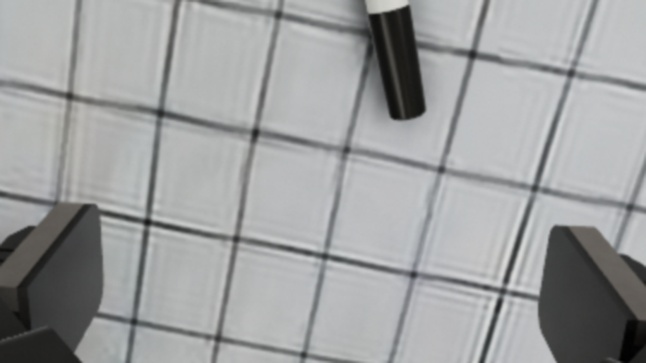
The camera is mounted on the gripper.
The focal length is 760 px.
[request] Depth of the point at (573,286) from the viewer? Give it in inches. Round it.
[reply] 5
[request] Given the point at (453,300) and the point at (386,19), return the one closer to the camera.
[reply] point at (386,19)
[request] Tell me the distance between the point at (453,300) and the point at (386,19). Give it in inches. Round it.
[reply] 5
